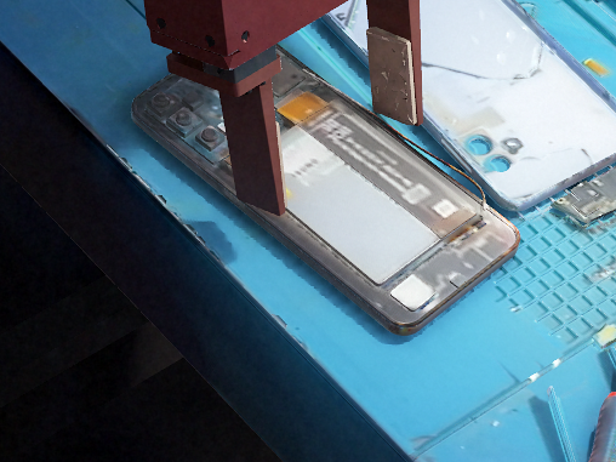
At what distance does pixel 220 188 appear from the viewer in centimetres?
112.8

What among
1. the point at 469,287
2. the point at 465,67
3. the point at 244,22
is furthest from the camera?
the point at 465,67

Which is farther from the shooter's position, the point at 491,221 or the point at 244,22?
the point at 491,221

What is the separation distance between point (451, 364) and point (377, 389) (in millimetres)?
32

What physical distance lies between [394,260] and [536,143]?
94 mm

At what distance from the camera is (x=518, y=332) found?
3.600 ft

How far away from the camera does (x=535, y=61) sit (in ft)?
3.903

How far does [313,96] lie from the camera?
1.157 m

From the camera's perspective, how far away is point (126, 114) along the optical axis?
1.156 metres

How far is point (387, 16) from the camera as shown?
3.710 ft

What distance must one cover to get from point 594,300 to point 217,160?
162mm

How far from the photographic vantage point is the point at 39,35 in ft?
3.876

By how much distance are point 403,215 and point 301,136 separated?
0.187ft

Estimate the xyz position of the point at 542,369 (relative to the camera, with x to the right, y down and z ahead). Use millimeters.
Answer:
(91, 54, 1085)

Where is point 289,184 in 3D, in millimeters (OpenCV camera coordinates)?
(-8, -19, 1126)

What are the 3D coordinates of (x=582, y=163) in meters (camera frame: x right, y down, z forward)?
(0.113, -0.028, 1.154)

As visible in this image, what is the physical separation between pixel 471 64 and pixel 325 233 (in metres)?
0.121

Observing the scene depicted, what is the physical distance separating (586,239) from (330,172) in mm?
107

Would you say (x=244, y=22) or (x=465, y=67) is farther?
(x=465, y=67)

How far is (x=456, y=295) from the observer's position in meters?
1.099

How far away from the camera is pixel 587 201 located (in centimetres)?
113.7

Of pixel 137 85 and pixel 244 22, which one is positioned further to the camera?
pixel 137 85

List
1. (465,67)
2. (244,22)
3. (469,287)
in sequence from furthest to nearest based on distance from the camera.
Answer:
(465,67)
(469,287)
(244,22)
